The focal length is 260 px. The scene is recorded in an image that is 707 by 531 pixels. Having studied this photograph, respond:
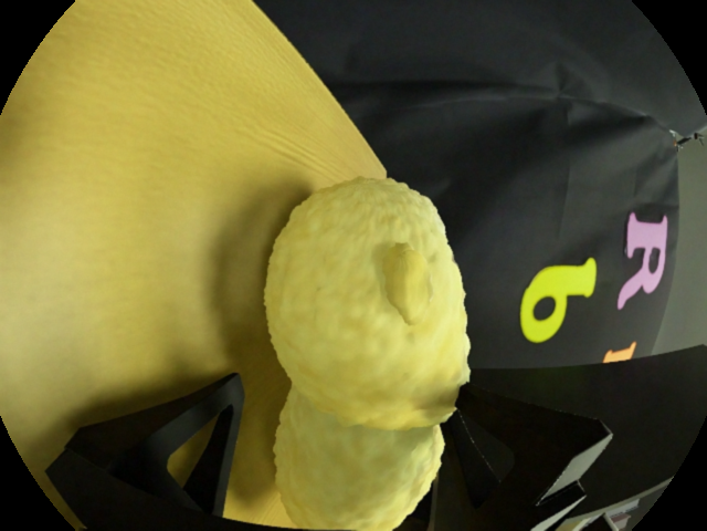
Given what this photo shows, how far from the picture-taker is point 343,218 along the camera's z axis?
94mm

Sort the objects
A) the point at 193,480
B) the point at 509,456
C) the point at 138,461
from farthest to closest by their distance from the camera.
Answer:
the point at 509,456 > the point at 193,480 > the point at 138,461

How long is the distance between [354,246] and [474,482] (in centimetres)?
9.9

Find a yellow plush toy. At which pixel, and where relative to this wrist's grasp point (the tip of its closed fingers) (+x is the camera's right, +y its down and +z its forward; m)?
[361,288], offset (0.009, -0.046, -0.029)

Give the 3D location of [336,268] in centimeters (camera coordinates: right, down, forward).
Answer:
(-0.5, 0.1, 8.1)

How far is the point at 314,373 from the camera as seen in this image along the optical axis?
8.2 centimetres

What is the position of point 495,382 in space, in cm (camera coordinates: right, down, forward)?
(23.6, 19.4, 36.7)

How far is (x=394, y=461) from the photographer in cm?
8.3

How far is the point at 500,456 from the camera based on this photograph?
0.215m

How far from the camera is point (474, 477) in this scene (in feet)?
0.227

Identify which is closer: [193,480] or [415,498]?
[193,480]

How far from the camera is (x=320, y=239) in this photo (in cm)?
8.9

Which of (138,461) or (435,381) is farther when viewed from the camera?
(435,381)

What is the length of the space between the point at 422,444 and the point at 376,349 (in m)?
0.059

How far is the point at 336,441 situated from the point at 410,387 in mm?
42

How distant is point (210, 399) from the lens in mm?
73

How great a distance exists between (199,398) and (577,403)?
0.468 m

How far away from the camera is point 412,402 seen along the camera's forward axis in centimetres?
7.9
